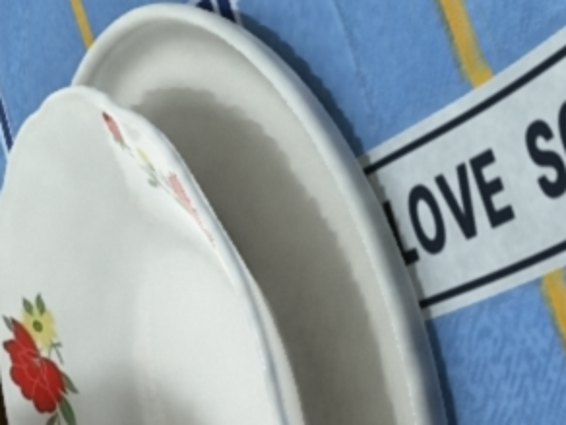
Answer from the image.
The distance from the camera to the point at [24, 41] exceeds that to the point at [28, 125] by 3.3 inches.
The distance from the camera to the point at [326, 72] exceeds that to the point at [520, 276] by 1.8 inches.
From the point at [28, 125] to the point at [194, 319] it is 2.8 inches.
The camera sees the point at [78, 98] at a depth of 14.3 inches.
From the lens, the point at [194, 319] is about 15.0 inches away.
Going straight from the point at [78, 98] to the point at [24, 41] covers 4.8 inches.
